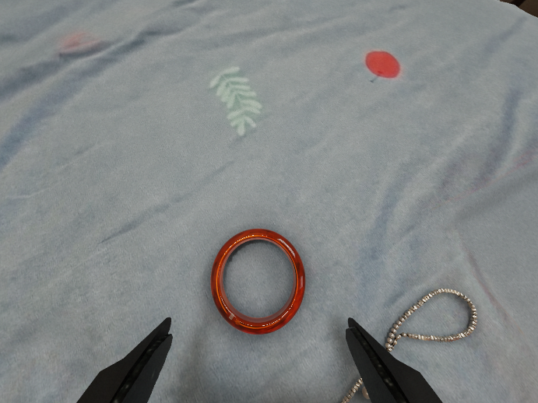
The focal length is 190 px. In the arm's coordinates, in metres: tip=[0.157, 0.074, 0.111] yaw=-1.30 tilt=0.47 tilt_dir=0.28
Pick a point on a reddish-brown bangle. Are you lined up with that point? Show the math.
Reddish-brown bangle: at (247, 324)
Going straight down, the gripper lands at: (259, 291)
Error right in the image ≈ -0.008 m
Error up in the image ≈ -0.018 m
Image right, in the arm's axes = (cos(yaw), sin(yaw)) = (cos(-1.30), sin(-1.30)) = (0.267, -0.964)
Image up, in the arm's axes = (-sin(yaw), cos(yaw)) = (0.964, 0.267)
Move = error right × image right + error up × image up = -0.008 × (0.267, -0.964) + (-0.018) × (0.964, 0.267) = (-0.019, 0.003) m
Target = tip + move = (0.157, 0.074) + (-0.019, 0.003) = (0.138, 0.077) m
Length of the move = √((-0.019)² + 0.003²) = 0.019 m
Lined up (within 0.02 m)? 0.019 < 0.02, so yes
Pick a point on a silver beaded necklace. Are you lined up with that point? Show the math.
Silver beaded necklace: at (471, 325)
Going straight down, the gripper lands at: (259, 291)
Error right in the image ≈ 0.166 m
Error up in the image ≈ -0.022 m
Image right, in the arm's axes = (cos(yaw), sin(yaw)) = (cos(-1.30), sin(-1.30)) = (0.267, -0.964)
Image up, in the arm's axes = (-sin(yaw), cos(yaw)) = (0.964, 0.267)
Move = error right × image right + error up × image up = 0.166 × (0.267, -0.964) + (-0.022) × (0.964, 0.267) = (0.023, -0.166) m
Target = tip + move = (0.157, 0.074) + (0.023, -0.166) = (0.180, -0.092) m
Length of the move = √(0.023² + (-0.166)²) = 0.168 m
Lined up (within 0.02 m)? 0.168 ≥ 0.02, so no
